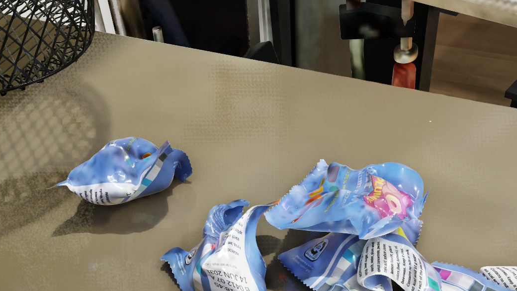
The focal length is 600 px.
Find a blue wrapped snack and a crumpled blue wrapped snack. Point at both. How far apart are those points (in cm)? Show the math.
Blue wrapped snack: at (371, 189), depth: about 26.2 cm
Crumpled blue wrapped snack: at (227, 277), depth: about 25.9 cm
Offset in the image plane: about 7.3 cm
Depth offset = 26.2 - 25.9 = 0.3 cm
Total distance = sqrt(offset in the image plane^2 + depth offset^2) = sqrt(7.3^2 + 0.3^2) = 7.3 cm
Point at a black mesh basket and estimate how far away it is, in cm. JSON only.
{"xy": [88, 20], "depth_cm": 32.9}
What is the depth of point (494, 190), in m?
0.32
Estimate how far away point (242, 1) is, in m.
1.35
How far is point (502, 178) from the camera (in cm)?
32.4
